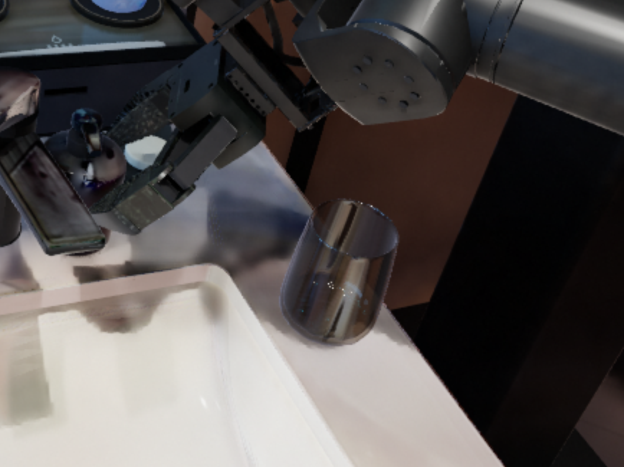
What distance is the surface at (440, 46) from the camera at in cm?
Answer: 61.0
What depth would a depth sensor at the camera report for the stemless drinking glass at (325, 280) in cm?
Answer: 77.9
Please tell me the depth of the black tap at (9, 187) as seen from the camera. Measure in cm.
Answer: 68.0
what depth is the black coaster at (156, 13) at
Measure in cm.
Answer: 98.6
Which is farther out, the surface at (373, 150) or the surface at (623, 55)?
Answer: surface at (373, 150)
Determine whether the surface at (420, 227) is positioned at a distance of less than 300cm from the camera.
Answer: yes
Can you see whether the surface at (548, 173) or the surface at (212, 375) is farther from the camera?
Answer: surface at (548, 173)
